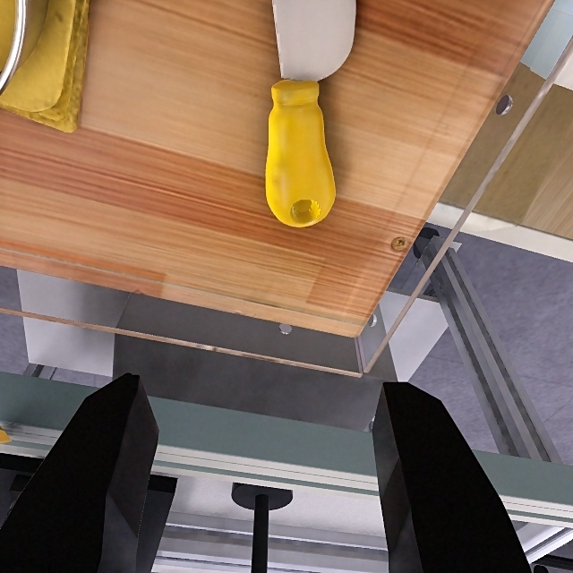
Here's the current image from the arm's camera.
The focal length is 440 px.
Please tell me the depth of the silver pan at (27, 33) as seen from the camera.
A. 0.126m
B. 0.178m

A

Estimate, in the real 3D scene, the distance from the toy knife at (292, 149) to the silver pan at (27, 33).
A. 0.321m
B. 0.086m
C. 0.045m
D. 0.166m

B

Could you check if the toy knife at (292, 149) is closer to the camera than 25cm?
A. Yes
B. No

A

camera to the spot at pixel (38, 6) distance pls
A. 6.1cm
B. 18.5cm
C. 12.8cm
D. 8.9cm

C

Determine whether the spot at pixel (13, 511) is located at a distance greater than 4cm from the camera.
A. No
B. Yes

B

